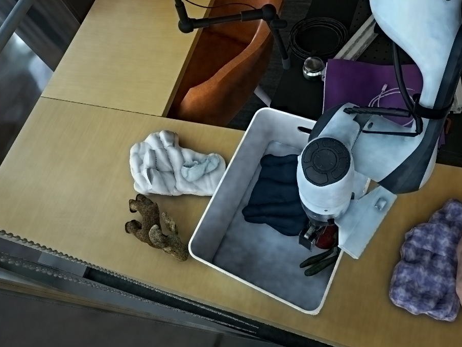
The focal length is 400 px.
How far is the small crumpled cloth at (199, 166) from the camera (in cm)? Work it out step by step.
Physical span ≈ 10.3 cm
Opposite edges: (182, 175), (218, 157)
Apparent span = √((218 − 182)² + (175 − 157)²) = 40 px
Distance from the camera = focal length × physical span / apparent span = 400 × 10.3 / 40 = 103.0 cm
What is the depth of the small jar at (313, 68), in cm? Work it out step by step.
Physical span ≈ 6.8 cm
Opposite edges: (310, 80), (317, 56)
Apparent span = √((317 − 310)² + (80 − 56)²) = 25 px
Distance from the camera = focal length × physical span / apparent span = 400 × 6.8 / 25 = 108.8 cm
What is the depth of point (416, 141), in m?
0.566
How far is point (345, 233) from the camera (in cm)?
68.4
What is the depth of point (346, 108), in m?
0.629
